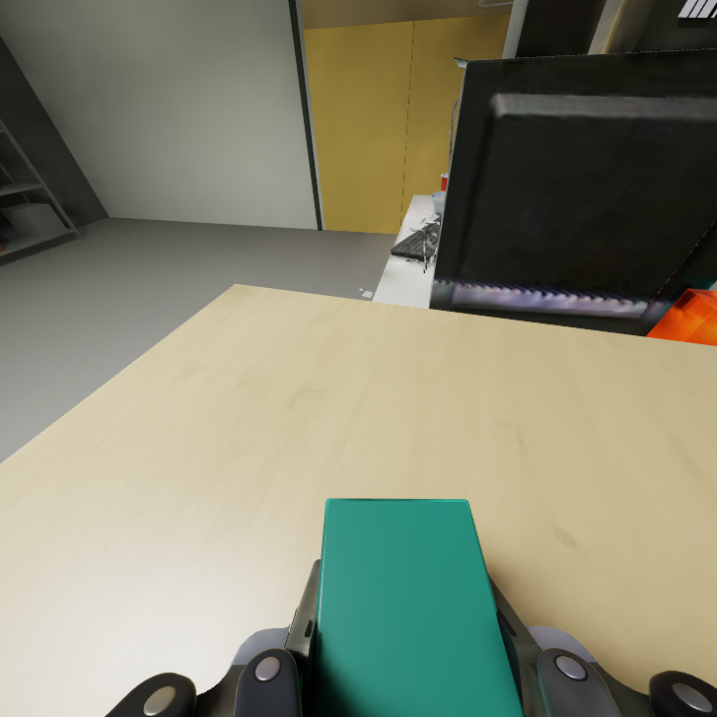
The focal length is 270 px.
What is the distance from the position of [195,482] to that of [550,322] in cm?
65.3

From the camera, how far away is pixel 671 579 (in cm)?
15.3

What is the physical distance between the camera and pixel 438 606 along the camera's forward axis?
0.250 feet

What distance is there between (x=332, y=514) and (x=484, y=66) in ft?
1.751

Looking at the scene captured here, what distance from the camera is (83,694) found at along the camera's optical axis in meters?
0.133

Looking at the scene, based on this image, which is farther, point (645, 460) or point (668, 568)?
point (645, 460)

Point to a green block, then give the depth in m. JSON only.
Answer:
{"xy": [428, 604], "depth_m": 0.077}

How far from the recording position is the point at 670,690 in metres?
0.052

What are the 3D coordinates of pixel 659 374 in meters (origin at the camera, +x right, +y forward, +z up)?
(0.302, 0.267, -0.015)

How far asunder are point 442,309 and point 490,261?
13.8cm

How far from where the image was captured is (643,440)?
0.216 meters

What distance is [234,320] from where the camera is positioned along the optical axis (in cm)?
35.8

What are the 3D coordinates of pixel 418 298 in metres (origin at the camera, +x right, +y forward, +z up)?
(0.153, 0.689, 0.154)

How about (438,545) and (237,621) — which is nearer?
(438,545)

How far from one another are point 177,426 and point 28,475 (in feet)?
0.327

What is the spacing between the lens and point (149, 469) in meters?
0.212

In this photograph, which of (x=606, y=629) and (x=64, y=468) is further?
(x=64, y=468)

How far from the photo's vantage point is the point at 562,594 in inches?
5.93
